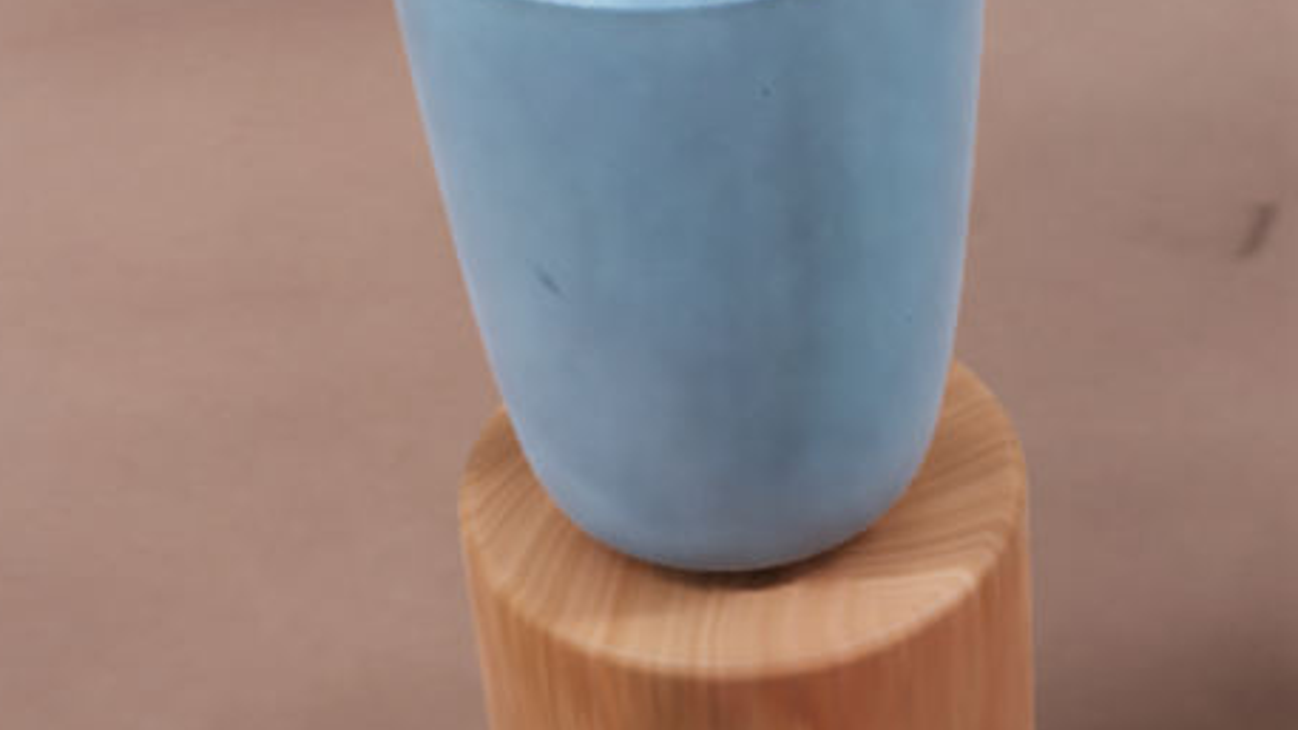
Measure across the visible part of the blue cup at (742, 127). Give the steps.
Actual size ≈ 7.1 cm
Edge pixels: (426, 127), (977, 127)
Size in the image = 977 − 426 = 551 px
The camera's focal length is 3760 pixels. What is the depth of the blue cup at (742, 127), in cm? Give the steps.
Depth = focal length × actual size ÷ size in the image = 3760 × 7.1 ÷ 551 = 48.5 cm
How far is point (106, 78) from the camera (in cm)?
87.3
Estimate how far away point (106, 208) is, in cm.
83.0
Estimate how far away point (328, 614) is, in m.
0.71
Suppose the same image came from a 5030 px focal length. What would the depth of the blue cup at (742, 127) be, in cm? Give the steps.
Depth = focal length × actual size ÷ size in the image = 5030 × 7.1 ÷ 551 = 64.8 cm
